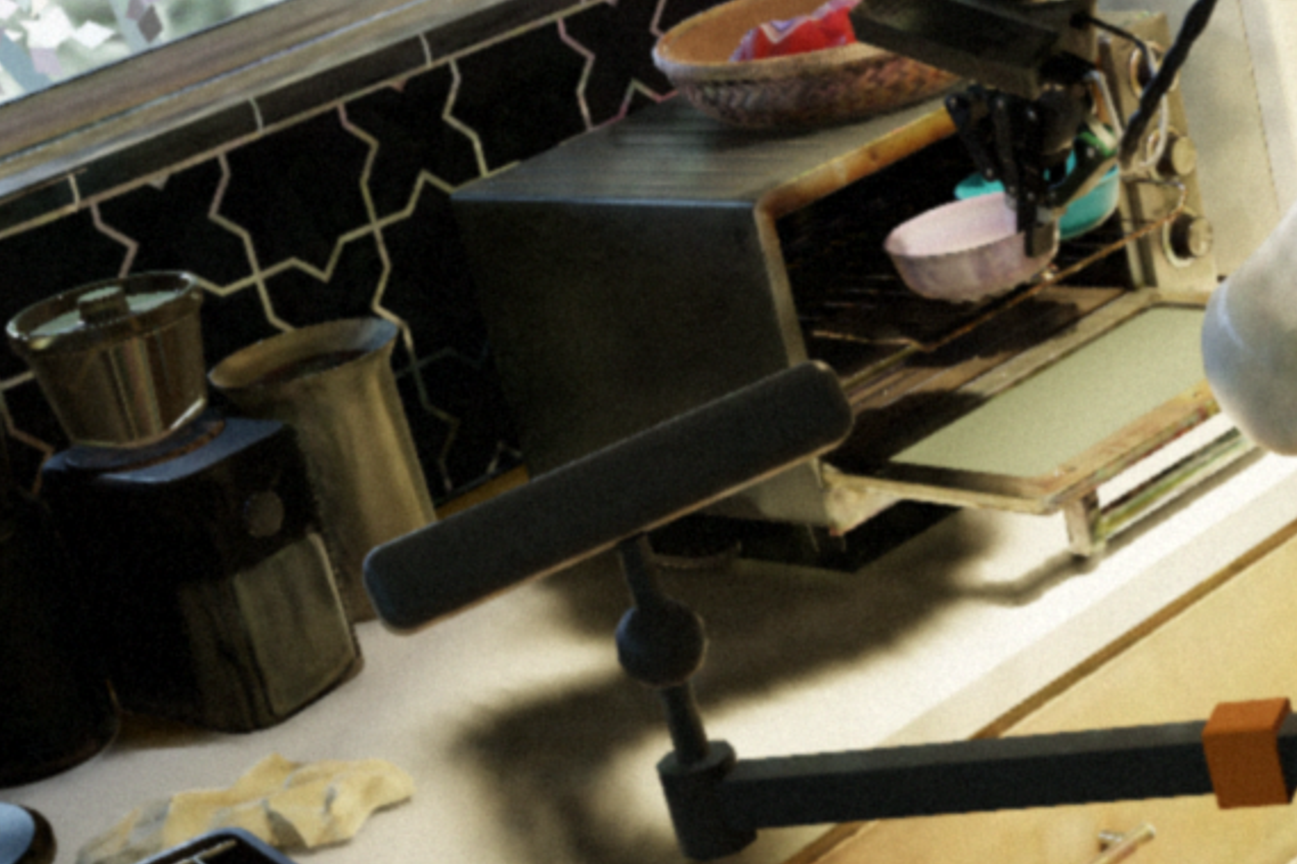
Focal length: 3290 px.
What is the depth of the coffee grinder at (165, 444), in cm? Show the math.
Actual size ≈ 30.0 cm
Edges: (110, 280), (261, 731)
Size in pixels = √((261 - 110)² + (731 - 280)²) = 476 px
Distance = focal length × actual size / size in pixels = 3290 × 30.0 / 476 = 207.4 cm
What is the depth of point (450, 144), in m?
2.419
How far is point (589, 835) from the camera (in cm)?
184.1
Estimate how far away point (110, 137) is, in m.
2.272
